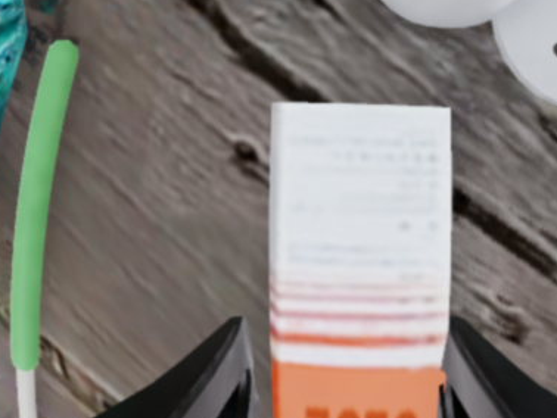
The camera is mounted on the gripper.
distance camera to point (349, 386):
9.1 cm.
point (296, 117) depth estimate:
9.1 cm.
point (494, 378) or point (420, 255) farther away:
Point (420, 255).
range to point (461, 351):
7.7 cm.
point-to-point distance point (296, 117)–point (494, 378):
6.3 cm.
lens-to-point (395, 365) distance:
9.0 cm.
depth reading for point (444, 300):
8.8 cm.
